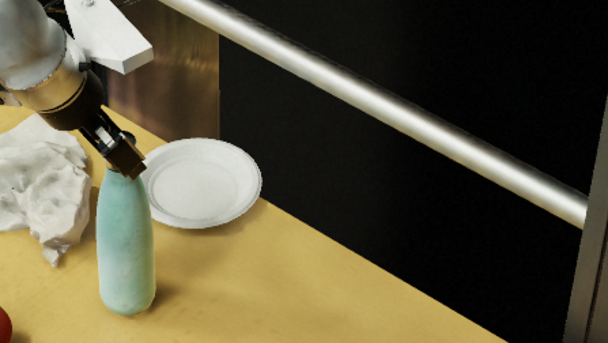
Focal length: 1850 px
Measured from the camera, the pale teal bottle at (117, 238) is two hundred sixteen centimetres away.
The camera depth at the white crumpled cloth at (36, 183) is two hundred thirty-four centimetres.
In camera coordinates, the white plate at (211, 189) has a depth of two hundred forty-two centimetres.
The Euclidean distance from the white crumpled cloth at (36, 183) to pixel (342, 339) measures forty-four centimetres.
The distance between the camera and pixel (550, 178) comes out to two hundred nineteen centimetres.
